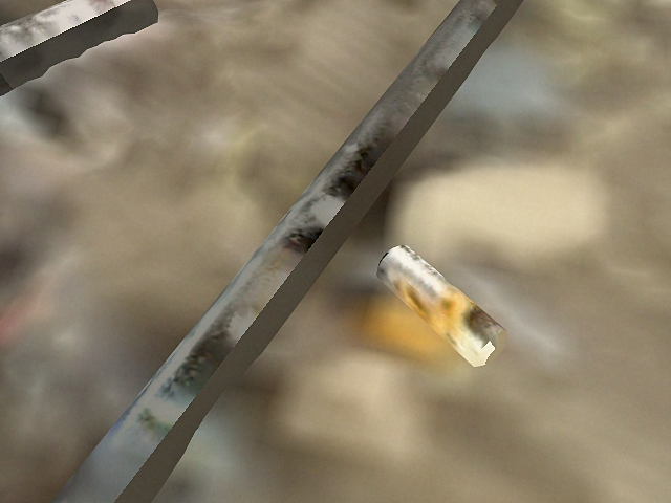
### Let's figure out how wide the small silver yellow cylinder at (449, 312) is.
0.012 metres

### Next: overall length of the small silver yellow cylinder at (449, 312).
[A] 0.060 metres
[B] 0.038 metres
[B] 0.038 metres

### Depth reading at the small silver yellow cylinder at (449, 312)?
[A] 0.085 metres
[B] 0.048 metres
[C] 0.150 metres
[C] 0.150 metres

